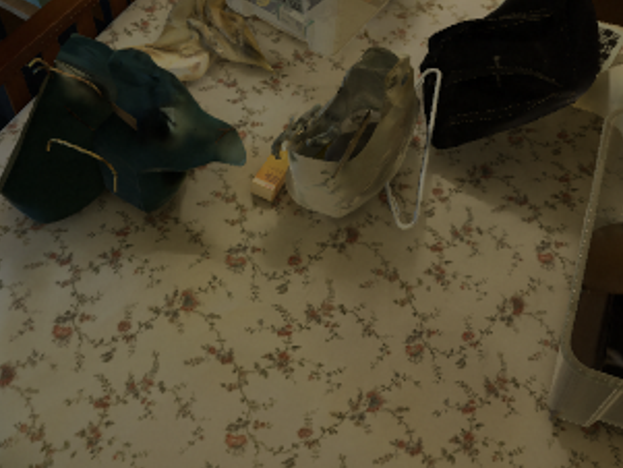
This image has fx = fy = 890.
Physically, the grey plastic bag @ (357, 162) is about 1 foot in length.
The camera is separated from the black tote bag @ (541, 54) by 6 feet.
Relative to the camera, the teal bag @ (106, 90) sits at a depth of 5 feet.
